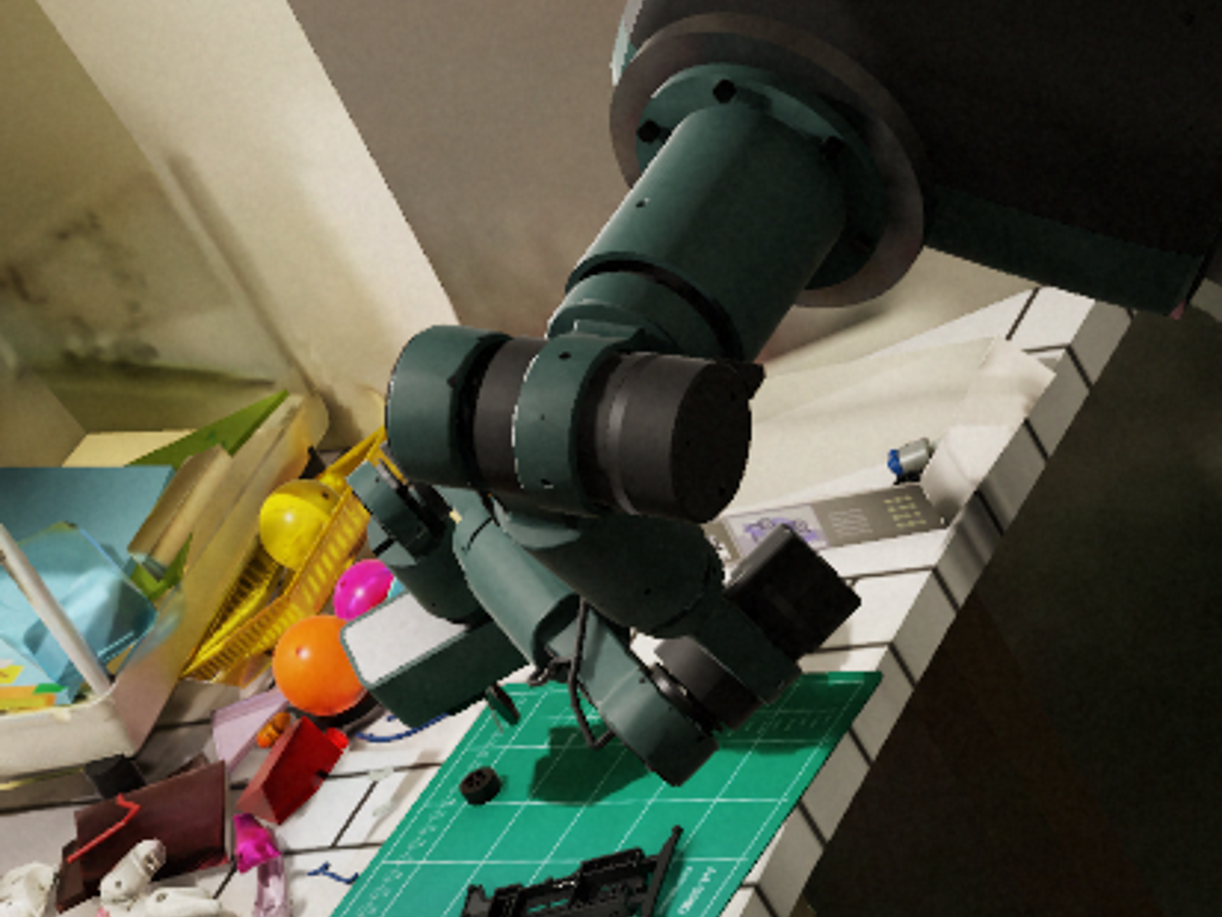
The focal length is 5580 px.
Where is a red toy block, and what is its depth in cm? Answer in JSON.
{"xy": [279, 797], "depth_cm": 342.2}
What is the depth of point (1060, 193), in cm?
268.2
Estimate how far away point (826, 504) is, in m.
3.357
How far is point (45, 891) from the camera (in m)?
3.469
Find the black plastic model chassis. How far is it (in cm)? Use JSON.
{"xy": [611, 871], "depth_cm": 318.7}
